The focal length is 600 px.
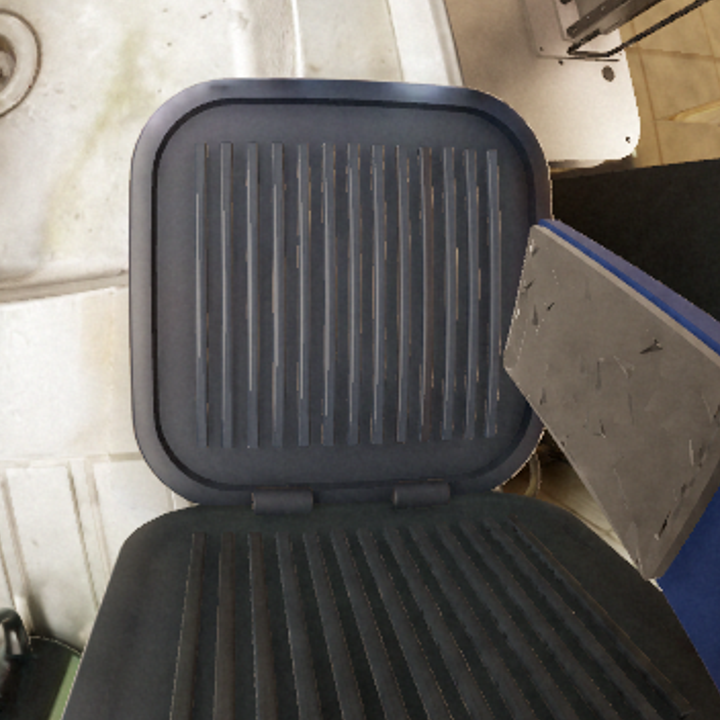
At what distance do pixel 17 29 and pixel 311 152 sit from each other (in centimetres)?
27.7

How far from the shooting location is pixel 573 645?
18.5 centimetres

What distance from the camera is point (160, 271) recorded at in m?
0.26

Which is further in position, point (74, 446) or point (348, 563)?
point (74, 446)

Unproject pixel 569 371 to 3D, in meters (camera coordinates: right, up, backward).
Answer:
(0.029, -0.002, -0.081)

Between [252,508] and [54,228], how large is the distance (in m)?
0.24

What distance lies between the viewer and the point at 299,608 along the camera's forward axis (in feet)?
0.66

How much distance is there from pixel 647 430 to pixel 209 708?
14.6 centimetres

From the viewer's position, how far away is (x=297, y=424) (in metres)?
0.28

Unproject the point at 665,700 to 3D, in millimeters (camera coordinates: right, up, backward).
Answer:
(99, -104, -151)

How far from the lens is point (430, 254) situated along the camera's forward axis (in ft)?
0.93

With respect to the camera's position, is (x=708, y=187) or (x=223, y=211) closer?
(x=223, y=211)

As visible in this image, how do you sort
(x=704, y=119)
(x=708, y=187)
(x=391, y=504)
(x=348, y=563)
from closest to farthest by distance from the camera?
(x=348, y=563) → (x=391, y=504) → (x=708, y=187) → (x=704, y=119)

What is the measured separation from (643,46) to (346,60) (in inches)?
56.69

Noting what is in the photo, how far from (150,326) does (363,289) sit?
101mm

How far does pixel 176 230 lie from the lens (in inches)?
10.26

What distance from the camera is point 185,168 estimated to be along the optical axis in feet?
0.84

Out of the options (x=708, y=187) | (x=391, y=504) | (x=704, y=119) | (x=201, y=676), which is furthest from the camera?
(x=704, y=119)

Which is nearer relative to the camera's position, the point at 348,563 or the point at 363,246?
the point at 348,563

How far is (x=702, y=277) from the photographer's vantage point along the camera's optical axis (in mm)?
683

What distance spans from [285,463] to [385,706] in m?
0.15

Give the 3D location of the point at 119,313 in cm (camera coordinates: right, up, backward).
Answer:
(-12.2, 2.2, -28.7)

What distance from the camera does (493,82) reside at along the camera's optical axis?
0.87m
